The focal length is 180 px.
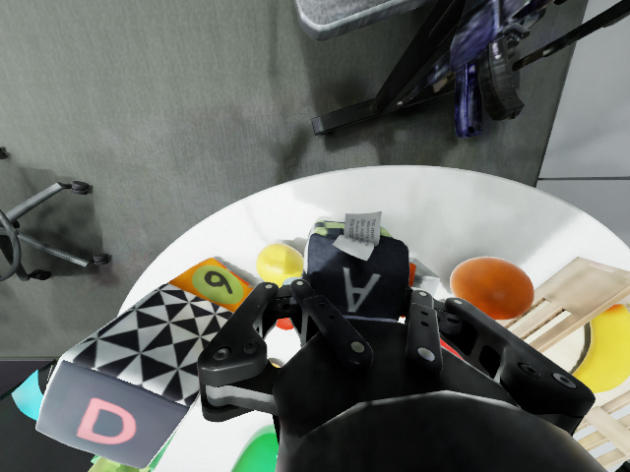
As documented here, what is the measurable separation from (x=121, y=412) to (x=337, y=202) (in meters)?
0.239

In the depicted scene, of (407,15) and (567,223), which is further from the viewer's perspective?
(407,15)

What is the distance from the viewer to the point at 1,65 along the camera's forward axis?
821 millimetres

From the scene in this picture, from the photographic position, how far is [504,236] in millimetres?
236

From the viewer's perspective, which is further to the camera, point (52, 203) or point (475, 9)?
point (52, 203)

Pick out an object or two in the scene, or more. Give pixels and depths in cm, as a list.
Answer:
- chair [8,249]: 91.7 cm
- orange fruit [503,288]: 18.7 cm
- soft block [128,421]: 11.2 cm

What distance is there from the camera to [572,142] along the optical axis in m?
0.764

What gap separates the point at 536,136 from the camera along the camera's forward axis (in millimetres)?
849

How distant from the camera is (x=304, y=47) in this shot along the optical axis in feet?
2.550

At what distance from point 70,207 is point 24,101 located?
0.499m

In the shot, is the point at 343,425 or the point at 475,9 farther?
the point at 475,9

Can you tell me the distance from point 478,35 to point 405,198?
0.168m

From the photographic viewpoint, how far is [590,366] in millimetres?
267

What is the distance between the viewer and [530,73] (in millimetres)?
783

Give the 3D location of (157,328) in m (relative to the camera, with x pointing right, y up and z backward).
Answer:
(-0.115, -0.068, -0.134)

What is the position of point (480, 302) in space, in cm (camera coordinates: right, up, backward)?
(17.9, -7.2, -19.8)

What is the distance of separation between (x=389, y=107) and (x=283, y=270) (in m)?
0.769

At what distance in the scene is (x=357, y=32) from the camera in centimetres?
75.9
